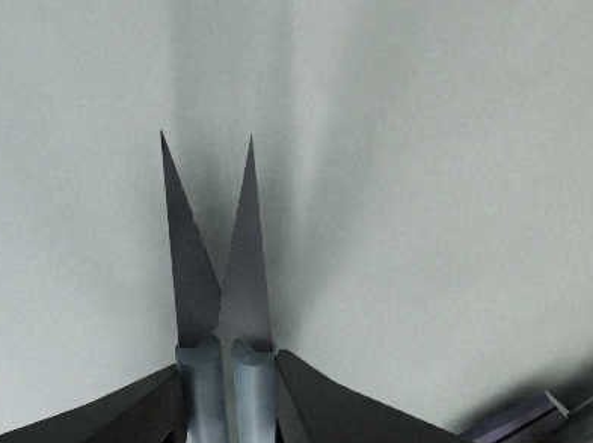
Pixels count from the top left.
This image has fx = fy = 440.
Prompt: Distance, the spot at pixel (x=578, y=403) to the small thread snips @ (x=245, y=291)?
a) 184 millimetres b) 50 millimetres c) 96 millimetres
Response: c

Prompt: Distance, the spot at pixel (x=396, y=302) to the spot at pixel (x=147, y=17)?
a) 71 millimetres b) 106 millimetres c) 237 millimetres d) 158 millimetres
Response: a

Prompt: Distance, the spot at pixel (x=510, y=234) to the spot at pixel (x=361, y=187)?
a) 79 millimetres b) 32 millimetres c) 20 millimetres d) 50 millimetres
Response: b

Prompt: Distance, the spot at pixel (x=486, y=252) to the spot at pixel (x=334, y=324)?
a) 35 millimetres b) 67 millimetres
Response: a

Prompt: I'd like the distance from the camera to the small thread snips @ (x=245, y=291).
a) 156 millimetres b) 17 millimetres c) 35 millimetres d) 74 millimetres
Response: d

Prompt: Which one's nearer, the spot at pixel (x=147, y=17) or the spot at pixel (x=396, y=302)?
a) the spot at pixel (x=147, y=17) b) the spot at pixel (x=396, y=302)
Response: a

